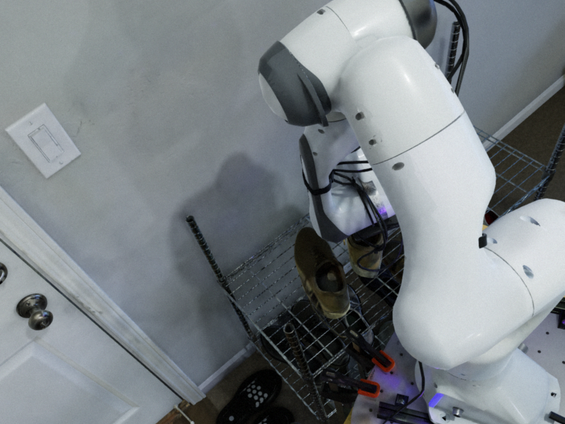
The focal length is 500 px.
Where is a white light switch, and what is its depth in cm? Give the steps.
Position in the image: (27, 122)
Opposite edges: (25, 154), (62, 127)
Size in the image = sqrt((62 - 25)**2 + (154 - 127)**2) = 46 px
Physical size ~ 7.9 cm
Distance = focal length * physical size / size in the image = 500 * 7.9 / 46 = 85.9 cm
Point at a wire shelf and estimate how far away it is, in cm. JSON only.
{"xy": [223, 282], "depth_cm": 144.1}
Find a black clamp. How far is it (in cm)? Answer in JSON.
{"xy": [335, 394], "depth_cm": 98.5}
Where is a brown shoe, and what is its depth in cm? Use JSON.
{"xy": [324, 265], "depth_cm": 137.1}
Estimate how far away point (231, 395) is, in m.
1.876
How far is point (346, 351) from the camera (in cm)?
105.5
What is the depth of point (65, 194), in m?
0.976
